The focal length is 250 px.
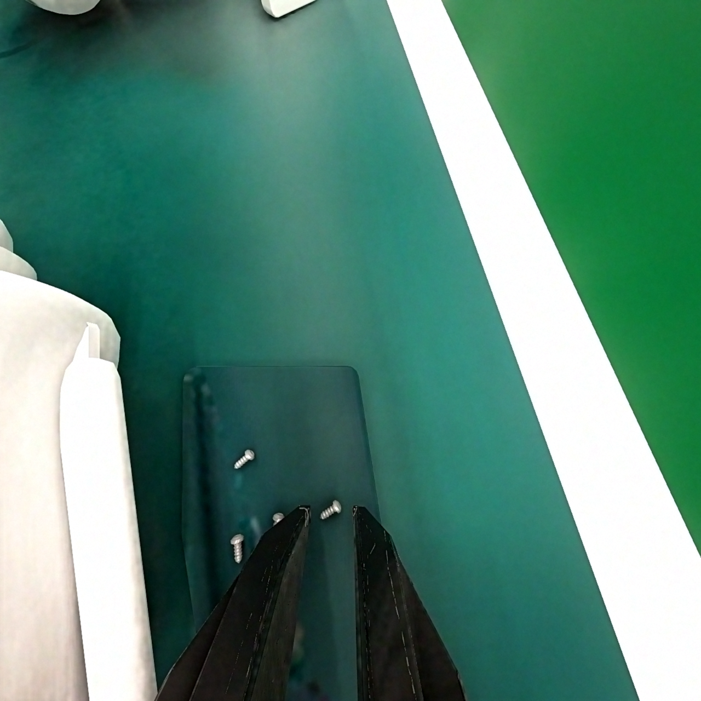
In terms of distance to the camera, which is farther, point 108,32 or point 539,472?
point 108,32

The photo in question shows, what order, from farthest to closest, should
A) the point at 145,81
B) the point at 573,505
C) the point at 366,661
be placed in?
the point at 145,81 → the point at 573,505 → the point at 366,661

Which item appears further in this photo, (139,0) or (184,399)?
(139,0)

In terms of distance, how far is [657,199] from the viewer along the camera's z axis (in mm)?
134

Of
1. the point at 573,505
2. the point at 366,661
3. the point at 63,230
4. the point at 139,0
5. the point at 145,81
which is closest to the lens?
the point at 366,661

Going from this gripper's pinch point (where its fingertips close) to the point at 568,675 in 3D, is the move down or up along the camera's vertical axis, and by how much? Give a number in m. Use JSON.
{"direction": "down", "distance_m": 0.052}

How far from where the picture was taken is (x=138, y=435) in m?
0.101

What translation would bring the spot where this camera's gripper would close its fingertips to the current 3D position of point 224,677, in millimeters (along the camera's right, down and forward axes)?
(-12, -6, -46)

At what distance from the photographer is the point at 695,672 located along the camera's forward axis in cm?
8.1

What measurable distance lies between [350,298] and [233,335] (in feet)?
0.184

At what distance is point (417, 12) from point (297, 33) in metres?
0.088

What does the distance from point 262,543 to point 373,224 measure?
13.4 centimetres

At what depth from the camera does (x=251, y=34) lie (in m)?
0.173

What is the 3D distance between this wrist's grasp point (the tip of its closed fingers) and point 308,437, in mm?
27

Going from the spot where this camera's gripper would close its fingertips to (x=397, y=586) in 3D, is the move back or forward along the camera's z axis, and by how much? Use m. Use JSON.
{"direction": "back", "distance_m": 0.034}

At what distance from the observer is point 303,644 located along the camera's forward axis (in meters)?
0.081

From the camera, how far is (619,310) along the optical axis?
0.116 meters

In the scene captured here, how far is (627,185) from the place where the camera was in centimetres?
13.6

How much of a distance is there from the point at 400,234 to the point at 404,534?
13.1 centimetres

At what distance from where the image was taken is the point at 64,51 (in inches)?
6.63

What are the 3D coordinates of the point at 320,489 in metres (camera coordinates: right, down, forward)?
(-0.011, 0.051, 0.093)

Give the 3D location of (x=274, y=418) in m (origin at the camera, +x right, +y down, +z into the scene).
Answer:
(-0.030, 0.027, 0.100)

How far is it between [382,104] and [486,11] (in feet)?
0.413

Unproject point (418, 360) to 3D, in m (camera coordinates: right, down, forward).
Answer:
(0.029, 0.004, 0.109)

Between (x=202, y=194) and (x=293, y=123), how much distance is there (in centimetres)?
7.0

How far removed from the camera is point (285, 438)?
9.8 cm
